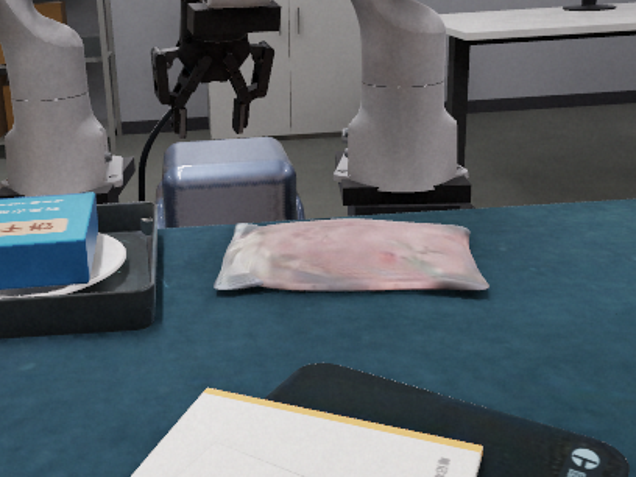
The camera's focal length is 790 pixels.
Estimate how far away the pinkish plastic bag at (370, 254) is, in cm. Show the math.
Real size ≈ 27.1 cm
Edge pixels: (224, 254), (472, 254)
Size in the image = 472 − 224 = 248 px
Distance = focal length × real size / size in the image = 790 × 27.1 / 248 = 86.3 cm
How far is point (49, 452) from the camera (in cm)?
57.8
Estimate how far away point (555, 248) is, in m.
0.89
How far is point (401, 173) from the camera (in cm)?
105.6
